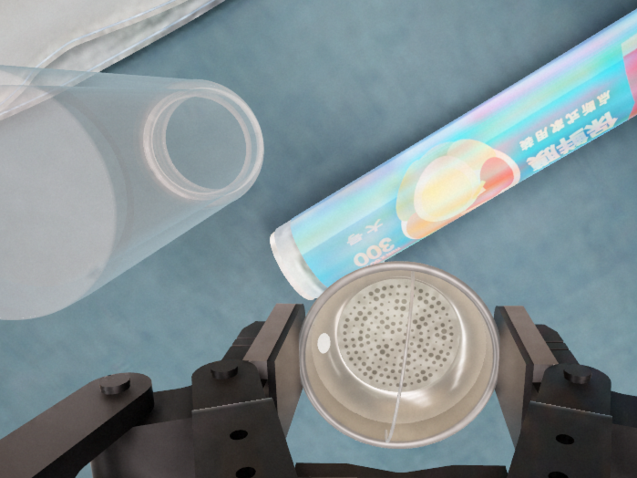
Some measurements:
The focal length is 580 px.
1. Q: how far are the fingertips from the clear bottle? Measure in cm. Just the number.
9.9
